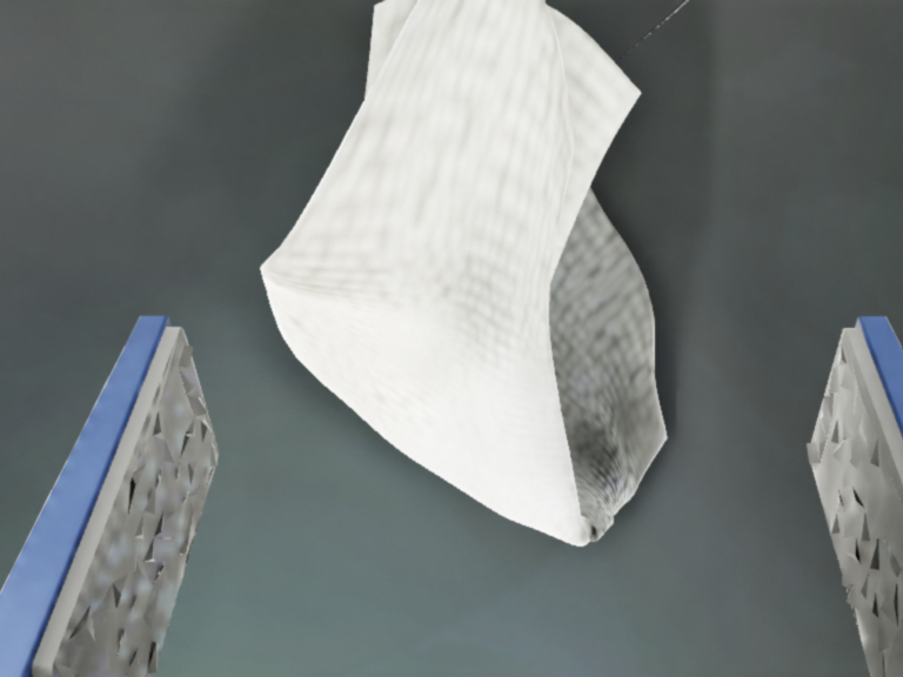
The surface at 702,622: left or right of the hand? The answer is right.
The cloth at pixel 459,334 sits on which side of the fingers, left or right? Left, judging by the image.
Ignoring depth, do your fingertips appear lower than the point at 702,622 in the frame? No.
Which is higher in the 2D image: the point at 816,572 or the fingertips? The fingertips are higher in the 2D image.
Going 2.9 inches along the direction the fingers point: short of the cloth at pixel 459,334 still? No.
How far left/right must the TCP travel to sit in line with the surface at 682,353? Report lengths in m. For the surface at 682,353: 0.045 meters to the right.
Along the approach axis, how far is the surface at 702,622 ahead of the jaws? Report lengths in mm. Approx. 61 millimeters.
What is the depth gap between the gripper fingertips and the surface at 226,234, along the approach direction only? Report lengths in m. Estimated 0.120 meters.
